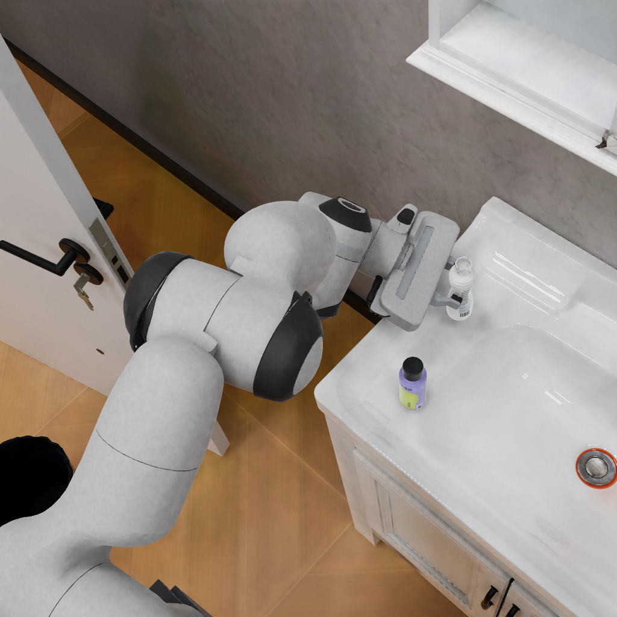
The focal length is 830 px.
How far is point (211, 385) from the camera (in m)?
0.789
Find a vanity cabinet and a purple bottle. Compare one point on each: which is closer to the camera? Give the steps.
Vanity cabinet: pixel (394, 519), depth ≈ 162.2 cm
Purple bottle: pixel (414, 397), depth ≈ 130.2 cm
Comparison: 130.2 < 162.2
Closer to the camera: purple bottle
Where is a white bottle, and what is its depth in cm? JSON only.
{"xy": [461, 273], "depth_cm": 126.3}
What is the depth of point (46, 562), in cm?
80.9
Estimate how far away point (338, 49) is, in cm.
150.5
